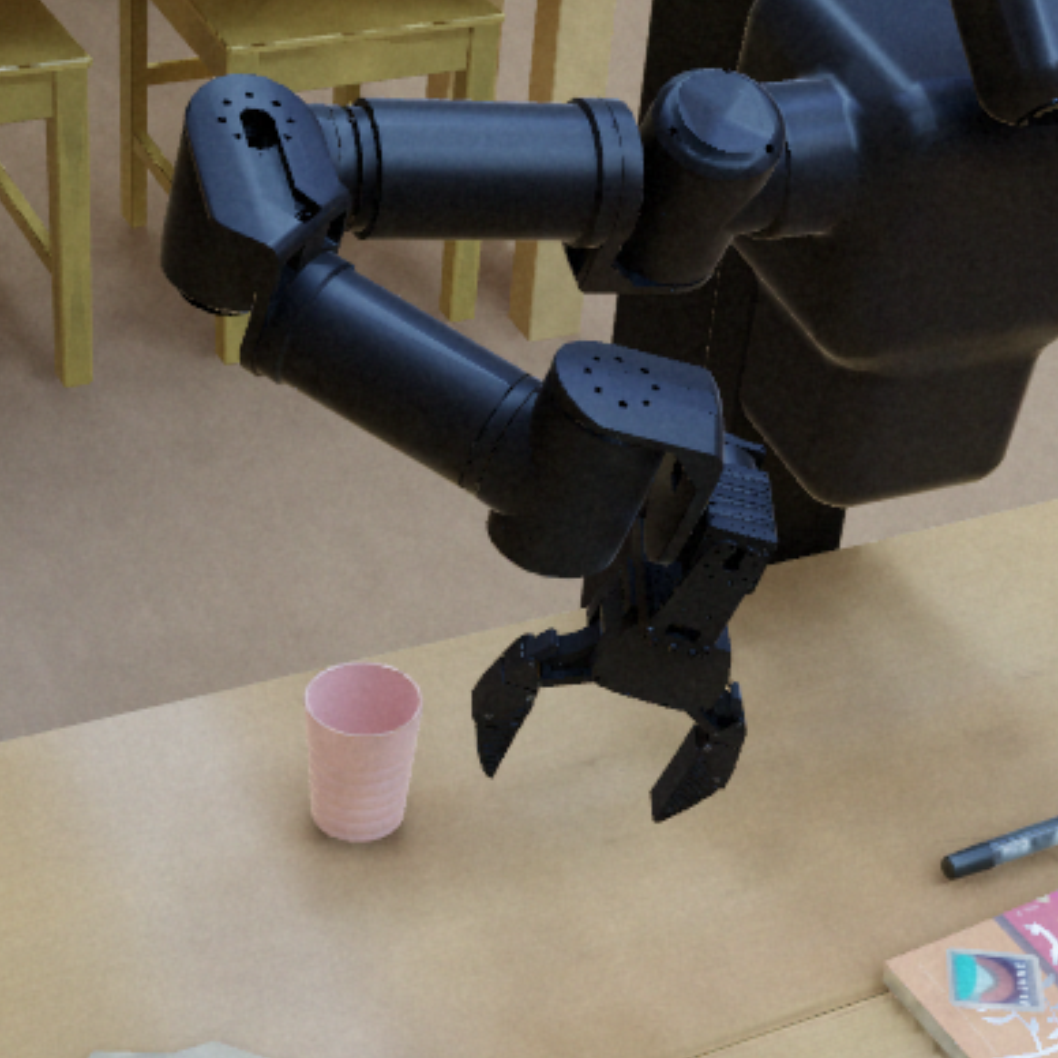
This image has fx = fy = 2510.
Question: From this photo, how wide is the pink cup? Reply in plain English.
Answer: The width across the pink cup works out to 0.07 m.

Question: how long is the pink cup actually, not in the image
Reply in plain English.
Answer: From one end to the other, the pink cup is roughly 0.12 m.

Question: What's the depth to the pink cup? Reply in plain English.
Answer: The pink cup sits 1.67 m from the camera.

